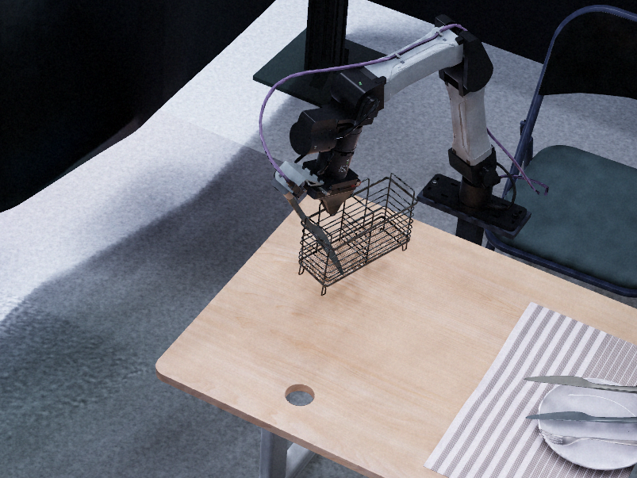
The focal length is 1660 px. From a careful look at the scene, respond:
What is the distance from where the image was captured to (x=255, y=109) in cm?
442.4

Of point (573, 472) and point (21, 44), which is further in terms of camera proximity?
point (21, 44)

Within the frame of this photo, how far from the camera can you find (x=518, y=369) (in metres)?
2.900

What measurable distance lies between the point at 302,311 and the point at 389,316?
0.516 feet

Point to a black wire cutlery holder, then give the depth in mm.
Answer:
[362, 234], 2898 mm

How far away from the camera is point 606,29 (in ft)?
11.434

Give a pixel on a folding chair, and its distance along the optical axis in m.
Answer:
(595, 201), 3.512 m

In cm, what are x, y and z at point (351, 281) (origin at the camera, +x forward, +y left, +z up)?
(304.8, -6.1, -7.7)

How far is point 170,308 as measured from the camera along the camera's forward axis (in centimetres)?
384.0

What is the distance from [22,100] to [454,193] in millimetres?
1044

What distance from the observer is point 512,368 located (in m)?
2.901

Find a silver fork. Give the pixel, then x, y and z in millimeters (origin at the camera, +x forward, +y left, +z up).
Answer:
(627, 442), at (2757, -513, -339)

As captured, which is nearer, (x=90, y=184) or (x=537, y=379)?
(x=537, y=379)

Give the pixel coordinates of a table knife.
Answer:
[633,389]

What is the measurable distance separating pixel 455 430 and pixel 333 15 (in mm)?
1847

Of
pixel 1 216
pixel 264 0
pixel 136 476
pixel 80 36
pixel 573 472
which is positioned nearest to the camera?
pixel 573 472

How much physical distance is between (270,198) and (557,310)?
1284mm

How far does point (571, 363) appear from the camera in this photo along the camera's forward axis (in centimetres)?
291.7

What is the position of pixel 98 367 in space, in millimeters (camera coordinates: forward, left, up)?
(3689, 488, -285)

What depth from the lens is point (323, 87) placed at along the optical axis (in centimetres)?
447.8

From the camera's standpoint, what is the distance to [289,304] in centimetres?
299.3
